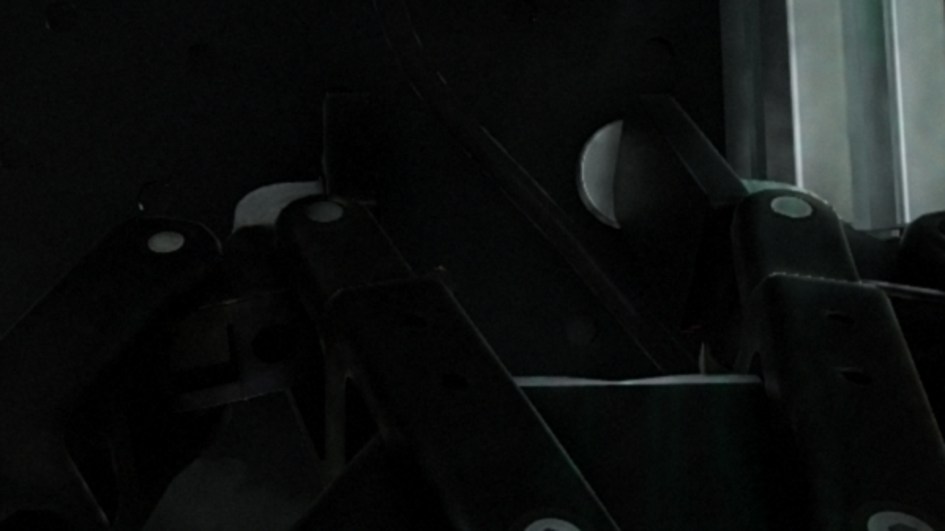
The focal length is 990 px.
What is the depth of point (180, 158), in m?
0.170
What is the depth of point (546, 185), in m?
0.172
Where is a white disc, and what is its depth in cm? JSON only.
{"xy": [598, 194], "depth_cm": 16.8}
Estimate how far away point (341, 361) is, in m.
0.096
